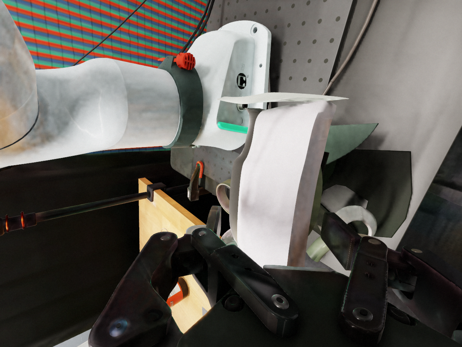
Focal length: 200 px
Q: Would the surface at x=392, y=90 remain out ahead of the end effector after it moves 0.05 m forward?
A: yes
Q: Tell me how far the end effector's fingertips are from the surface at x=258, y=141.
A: roughly 0.060 m
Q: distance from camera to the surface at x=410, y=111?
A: roughly 0.247 m
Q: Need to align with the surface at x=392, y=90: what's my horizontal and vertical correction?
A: right 0.169 m, up 0.111 m
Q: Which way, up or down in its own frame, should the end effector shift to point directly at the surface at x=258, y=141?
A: up
